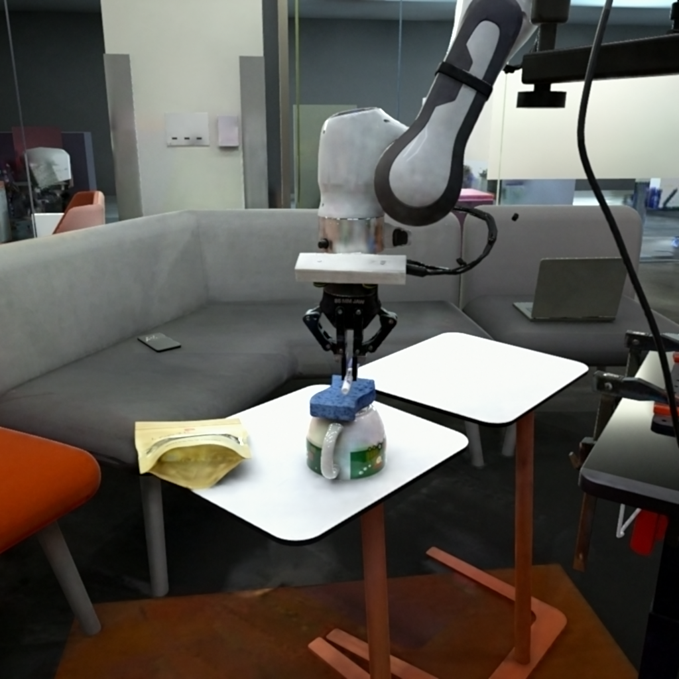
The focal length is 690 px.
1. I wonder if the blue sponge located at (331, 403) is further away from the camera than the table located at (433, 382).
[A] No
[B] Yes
[A]
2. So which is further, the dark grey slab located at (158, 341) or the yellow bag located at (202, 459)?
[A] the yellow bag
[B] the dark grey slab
[B]
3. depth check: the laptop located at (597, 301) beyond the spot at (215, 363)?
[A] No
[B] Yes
[B]
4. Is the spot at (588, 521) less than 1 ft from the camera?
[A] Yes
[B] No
[B]
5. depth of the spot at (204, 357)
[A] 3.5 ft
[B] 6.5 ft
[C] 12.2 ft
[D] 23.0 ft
[B]
